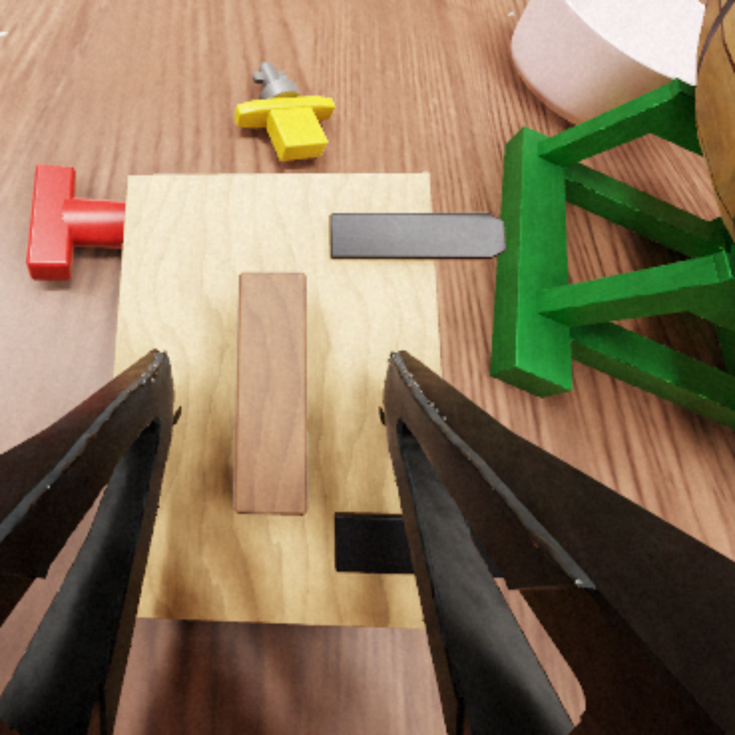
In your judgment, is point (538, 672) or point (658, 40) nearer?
point (538, 672)

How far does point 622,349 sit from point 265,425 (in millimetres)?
160

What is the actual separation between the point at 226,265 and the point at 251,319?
0.099 ft

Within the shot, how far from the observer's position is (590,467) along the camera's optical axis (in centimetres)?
19.0

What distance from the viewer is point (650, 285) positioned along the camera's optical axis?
0.159 meters

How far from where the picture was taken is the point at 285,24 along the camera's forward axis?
7.51 inches

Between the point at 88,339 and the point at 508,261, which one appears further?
the point at 508,261

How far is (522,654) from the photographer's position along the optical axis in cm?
8.5

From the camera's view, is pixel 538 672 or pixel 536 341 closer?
pixel 538 672

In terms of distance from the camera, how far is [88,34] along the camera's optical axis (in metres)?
0.139

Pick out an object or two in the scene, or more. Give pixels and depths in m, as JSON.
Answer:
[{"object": "yellow knob", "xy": [285, 130], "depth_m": 0.154}, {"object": "key", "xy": [52, 249], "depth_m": 0.104}]

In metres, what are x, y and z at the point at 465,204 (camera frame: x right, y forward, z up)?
(0.042, 0.205, 0.080)

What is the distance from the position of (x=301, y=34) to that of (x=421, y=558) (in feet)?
0.776

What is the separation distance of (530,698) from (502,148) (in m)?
0.225

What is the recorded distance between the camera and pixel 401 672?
0.464ft

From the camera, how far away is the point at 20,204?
115 mm

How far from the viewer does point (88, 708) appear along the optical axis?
2.71 inches

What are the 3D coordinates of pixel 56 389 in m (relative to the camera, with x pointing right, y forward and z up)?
(-0.091, 0.112, -0.006)
